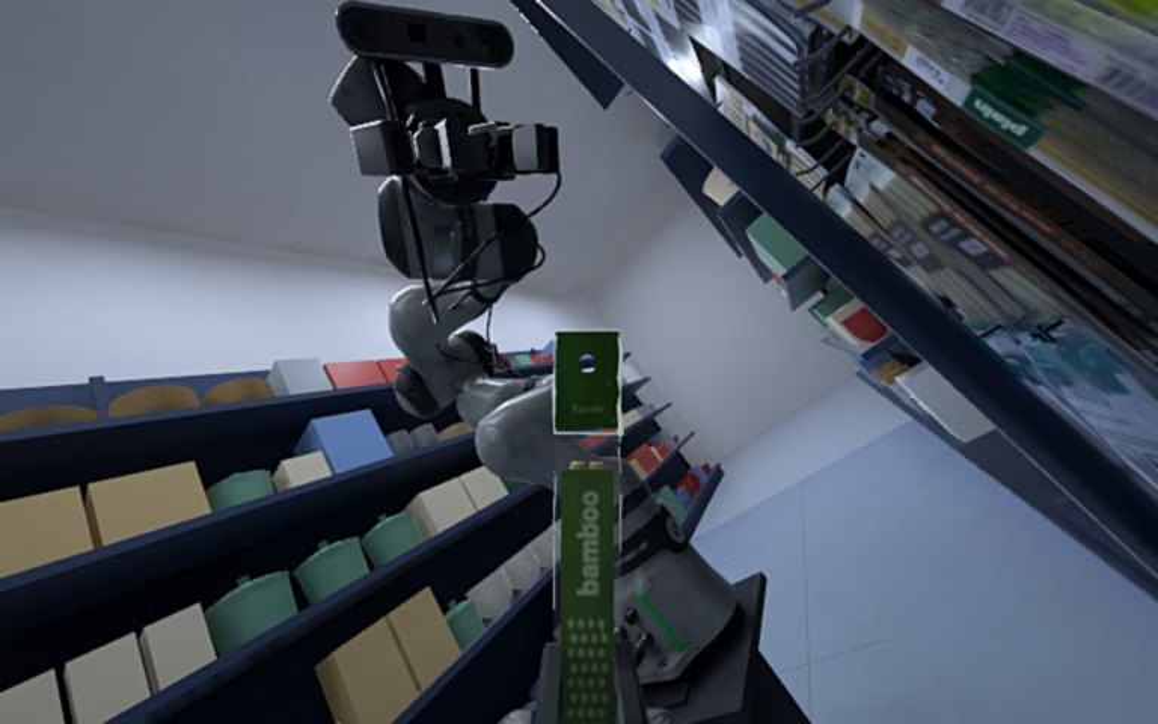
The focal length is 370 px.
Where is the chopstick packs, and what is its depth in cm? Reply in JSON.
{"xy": [1047, 139], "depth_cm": 19.7}
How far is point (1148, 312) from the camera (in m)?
0.29
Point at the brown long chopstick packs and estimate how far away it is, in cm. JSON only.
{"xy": [1007, 252], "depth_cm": 35.7}
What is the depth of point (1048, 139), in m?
0.20
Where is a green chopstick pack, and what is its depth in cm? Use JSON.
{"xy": [591, 647], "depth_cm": 13.0}
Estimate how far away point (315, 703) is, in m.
1.12
